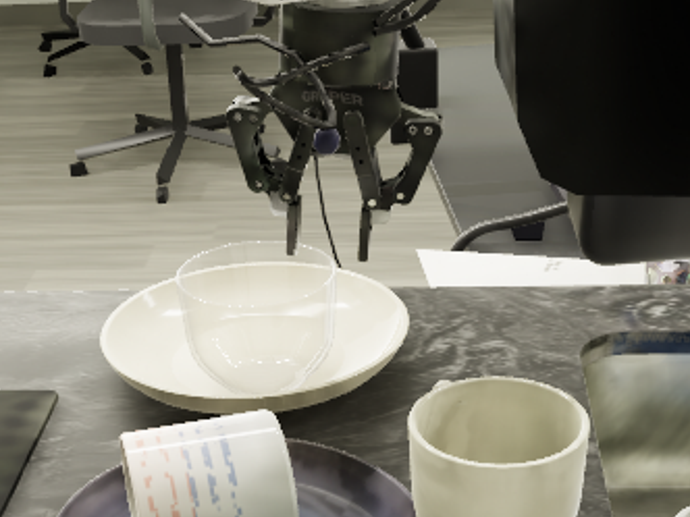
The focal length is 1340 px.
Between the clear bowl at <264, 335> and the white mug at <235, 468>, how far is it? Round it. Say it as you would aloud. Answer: Seventeen centimetres
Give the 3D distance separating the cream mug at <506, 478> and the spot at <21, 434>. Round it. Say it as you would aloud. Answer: Forty centimetres
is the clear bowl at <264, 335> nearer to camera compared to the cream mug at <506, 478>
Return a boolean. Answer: False
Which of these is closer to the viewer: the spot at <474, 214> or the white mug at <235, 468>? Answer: The white mug at <235, 468>
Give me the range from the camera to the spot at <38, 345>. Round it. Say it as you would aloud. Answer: One hundred five centimetres
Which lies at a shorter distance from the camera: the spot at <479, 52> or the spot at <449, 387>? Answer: The spot at <449, 387>
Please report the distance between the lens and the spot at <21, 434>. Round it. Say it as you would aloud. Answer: Ninety-one centimetres
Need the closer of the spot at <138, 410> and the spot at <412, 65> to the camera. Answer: The spot at <138, 410>
